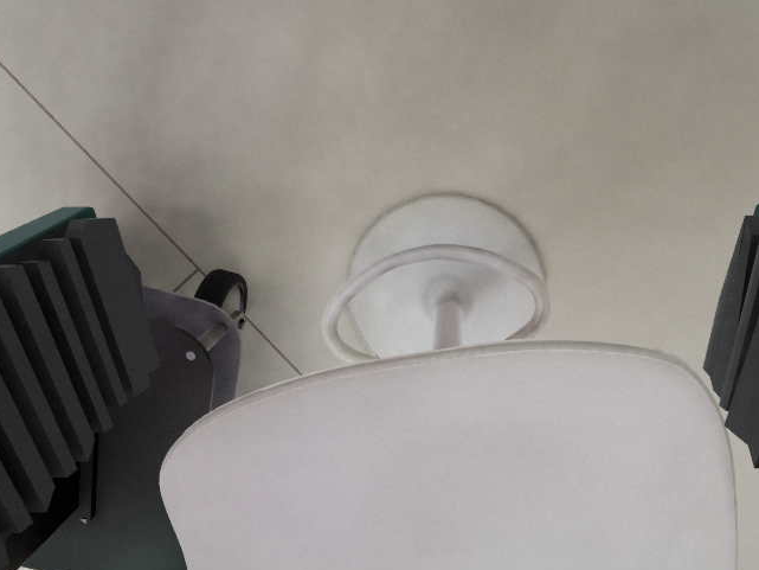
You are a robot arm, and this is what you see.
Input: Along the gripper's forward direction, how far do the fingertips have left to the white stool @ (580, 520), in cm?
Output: About 22.1 cm
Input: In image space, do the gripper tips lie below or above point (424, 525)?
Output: Above
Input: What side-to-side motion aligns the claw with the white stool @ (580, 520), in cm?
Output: Right 10.0 cm
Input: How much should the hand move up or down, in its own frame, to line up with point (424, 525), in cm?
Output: Down 28.9 cm
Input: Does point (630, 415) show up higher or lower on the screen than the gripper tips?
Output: Lower
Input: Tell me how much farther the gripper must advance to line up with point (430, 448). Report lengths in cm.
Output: About 22.7 cm
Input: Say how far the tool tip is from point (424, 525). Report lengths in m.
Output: About 0.363 m
